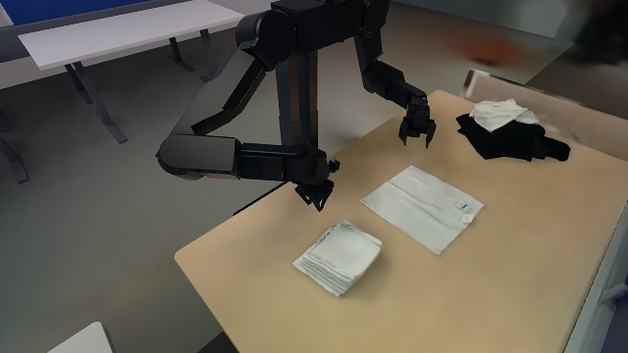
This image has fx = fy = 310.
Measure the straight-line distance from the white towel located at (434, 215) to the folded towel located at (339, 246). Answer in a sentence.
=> I get 37.8 cm.
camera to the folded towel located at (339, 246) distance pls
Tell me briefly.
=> Somewhere near 85.8 cm.
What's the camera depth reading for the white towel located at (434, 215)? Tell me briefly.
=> Somewhere near 102.9 cm.
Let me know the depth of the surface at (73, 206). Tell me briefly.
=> Estimated at 205.4 cm.
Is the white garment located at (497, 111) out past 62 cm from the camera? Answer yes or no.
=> yes
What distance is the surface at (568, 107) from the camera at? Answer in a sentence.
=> I'd estimate 137.4 cm.
